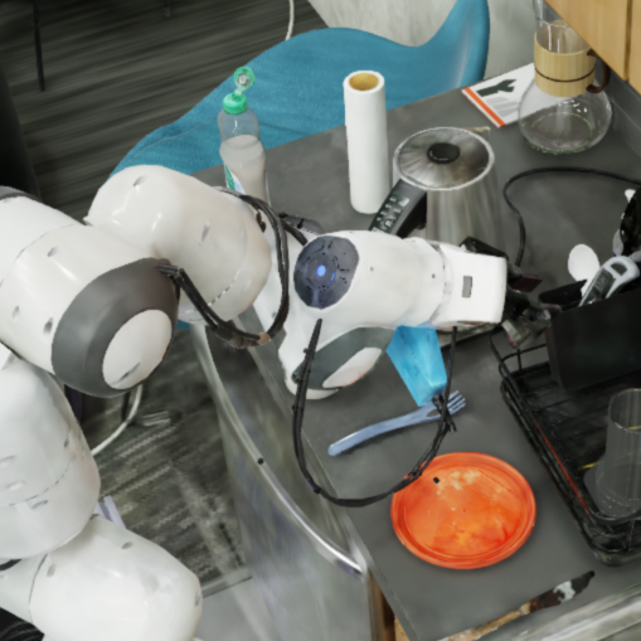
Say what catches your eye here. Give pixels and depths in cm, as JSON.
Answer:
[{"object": "black plate rack", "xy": [493, 333], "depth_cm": 187.0}, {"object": "white paper roll", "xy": [368, 184], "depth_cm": 218.2}]

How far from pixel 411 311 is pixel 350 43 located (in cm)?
155.8

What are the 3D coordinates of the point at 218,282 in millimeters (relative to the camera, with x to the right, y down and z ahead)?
(-84, -32, 1375)

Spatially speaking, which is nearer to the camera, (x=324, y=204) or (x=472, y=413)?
(x=472, y=413)

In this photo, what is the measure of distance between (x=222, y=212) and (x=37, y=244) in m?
0.17

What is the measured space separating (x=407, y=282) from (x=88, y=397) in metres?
1.75

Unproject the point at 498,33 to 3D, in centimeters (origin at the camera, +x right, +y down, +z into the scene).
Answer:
(33.1, -53.6, 303.9)

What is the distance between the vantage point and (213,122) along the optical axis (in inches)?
124.63

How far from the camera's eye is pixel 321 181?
7.469 feet

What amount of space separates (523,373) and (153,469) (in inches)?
51.00

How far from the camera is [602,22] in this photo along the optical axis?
61.21 inches

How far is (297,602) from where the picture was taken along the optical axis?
2.37 meters

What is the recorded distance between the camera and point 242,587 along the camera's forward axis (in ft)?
9.43

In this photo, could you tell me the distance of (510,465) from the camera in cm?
188.8

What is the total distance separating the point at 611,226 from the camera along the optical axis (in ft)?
7.09

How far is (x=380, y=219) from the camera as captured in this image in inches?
74.37

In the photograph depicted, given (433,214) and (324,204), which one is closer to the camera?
(433,214)
